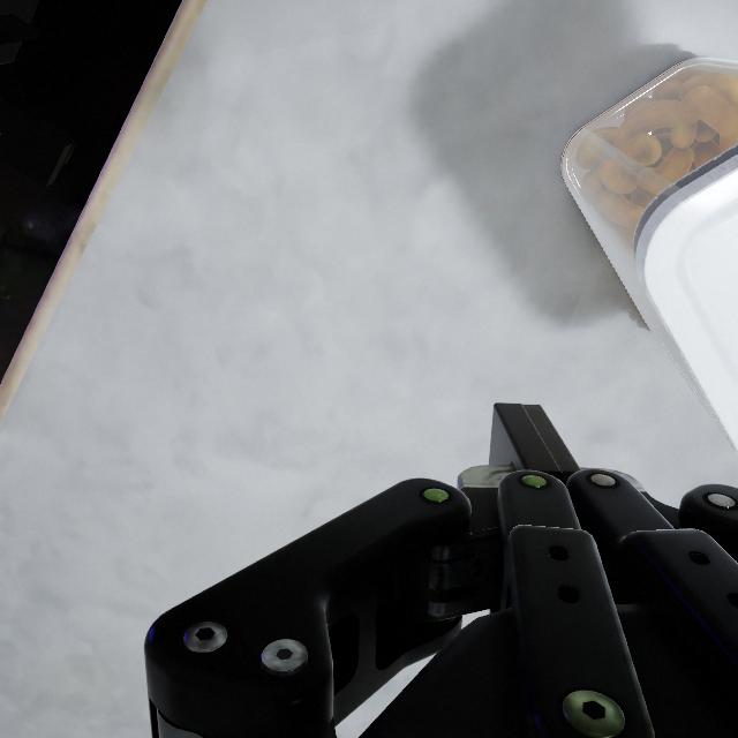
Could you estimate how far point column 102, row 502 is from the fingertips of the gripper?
15.9 inches
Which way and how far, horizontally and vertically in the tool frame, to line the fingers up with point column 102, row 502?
left by 8.9 inches, down by 7.1 inches
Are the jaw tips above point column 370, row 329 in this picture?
no
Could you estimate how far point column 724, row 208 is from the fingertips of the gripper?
4.9 inches
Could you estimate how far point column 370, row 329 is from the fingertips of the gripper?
10.6 inches
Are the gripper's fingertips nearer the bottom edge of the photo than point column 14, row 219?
yes
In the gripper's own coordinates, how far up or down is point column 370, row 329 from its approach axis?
down by 1.8 inches
